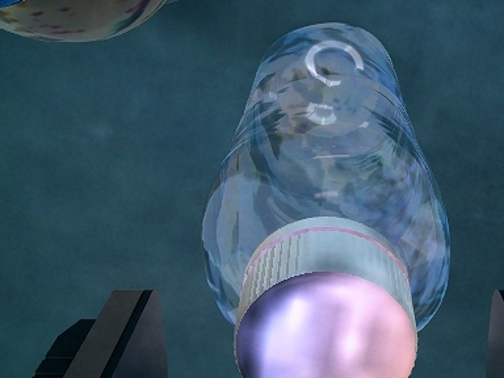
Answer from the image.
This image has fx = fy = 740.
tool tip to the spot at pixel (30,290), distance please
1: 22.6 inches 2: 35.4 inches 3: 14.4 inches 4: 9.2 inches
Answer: 4
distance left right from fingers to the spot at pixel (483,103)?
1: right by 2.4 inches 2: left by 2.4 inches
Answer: 1
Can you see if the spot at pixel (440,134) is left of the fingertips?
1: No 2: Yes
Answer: 1
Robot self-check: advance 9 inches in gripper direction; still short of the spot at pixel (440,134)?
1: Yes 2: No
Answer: 2
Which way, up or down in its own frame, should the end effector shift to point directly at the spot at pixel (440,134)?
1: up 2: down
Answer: 2
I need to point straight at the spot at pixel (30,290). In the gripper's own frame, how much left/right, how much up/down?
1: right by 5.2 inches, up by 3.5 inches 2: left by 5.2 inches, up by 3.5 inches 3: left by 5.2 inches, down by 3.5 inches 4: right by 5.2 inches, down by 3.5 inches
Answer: 3
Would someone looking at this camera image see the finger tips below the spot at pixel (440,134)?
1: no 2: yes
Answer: 2
